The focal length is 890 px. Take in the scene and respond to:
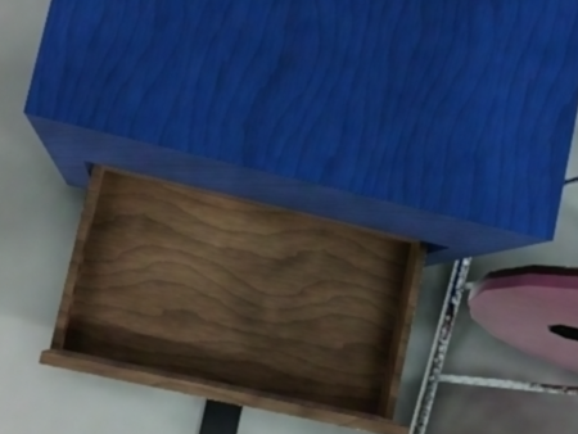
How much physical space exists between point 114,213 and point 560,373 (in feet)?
0.61

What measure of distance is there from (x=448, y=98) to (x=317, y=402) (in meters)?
0.12

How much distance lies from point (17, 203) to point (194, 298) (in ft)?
0.27

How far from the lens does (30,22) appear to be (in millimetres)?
337

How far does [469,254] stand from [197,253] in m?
0.09

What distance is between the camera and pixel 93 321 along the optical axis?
0.29 m

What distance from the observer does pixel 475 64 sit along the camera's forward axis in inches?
9.36

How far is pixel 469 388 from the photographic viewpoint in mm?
347

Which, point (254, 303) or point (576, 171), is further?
point (576, 171)

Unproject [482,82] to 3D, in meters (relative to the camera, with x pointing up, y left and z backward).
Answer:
(0.035, -0.051, -0.237)

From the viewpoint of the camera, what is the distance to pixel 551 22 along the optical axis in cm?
24.2

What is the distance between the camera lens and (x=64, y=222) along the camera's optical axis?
33.0 centimetres

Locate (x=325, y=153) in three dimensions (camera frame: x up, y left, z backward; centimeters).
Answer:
(1.6, -0.9, -22.8)

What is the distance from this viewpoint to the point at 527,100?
0.24 metres

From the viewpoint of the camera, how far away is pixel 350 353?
307mm

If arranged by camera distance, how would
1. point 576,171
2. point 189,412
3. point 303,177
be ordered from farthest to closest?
point 576,171 > point 189,412 > point 303,177

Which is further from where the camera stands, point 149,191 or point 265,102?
point 149,191

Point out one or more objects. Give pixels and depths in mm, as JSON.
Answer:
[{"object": "chest", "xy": [343, 135], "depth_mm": 230}, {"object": "silver wire plate shelf", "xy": [436, 369], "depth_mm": 340}]
